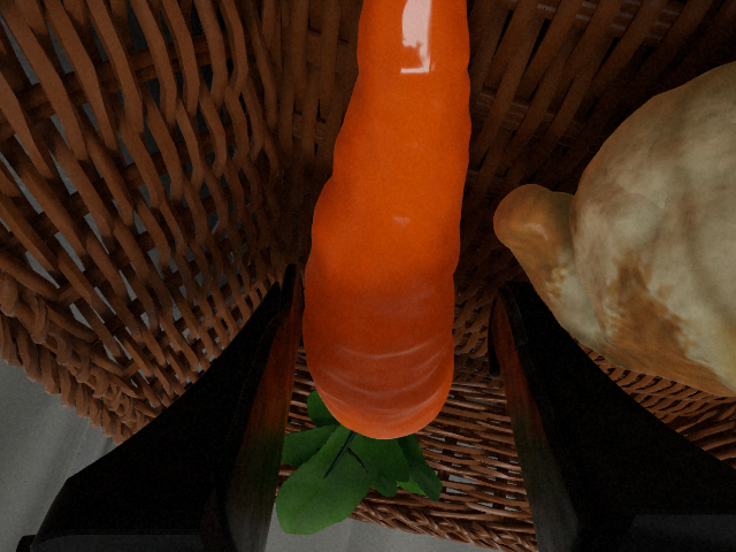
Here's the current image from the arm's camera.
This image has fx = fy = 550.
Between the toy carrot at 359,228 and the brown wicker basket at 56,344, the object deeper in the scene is the brown wicker basket.
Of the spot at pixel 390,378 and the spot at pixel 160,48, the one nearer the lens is the spot at pixel 160,48.
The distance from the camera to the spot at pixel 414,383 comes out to 12.8 cm.
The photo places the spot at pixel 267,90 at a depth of 10.9 cm.
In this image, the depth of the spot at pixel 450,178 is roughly 8.9 cm.
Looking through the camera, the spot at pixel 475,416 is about 22.5 cm away.
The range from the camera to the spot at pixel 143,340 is 14.8 cm.
